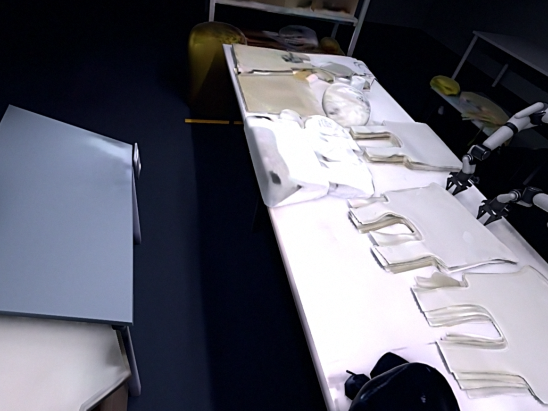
Determine whether the beige flat sheet at pixel (x=262, y=91) or the spot at (x=58, y=181) is closer to the camera.
The spot at (x=58, y=181) is closer.
More than 0.98 m between the camera and the spot at (x=140, y=216)?
Yes
I want to know how far the spot at (x=75, y=317) is from the camera. [meters]
I'd say 1.01 m.
Would you say the spot at (x=72, y=178) is behind the spot at (x=513, y=172), depth-wise, from the camera's view?
No
whats closer to the camera the spot at (x=180, y=322) or the spot at (x=502, y=329)
Going with the spot at (x=502, y=329).
Between the spot at (x=72, y=178) and the spot at (x=75, y=317), what's the distance, in meters?
Somewhere around 0.64 m.
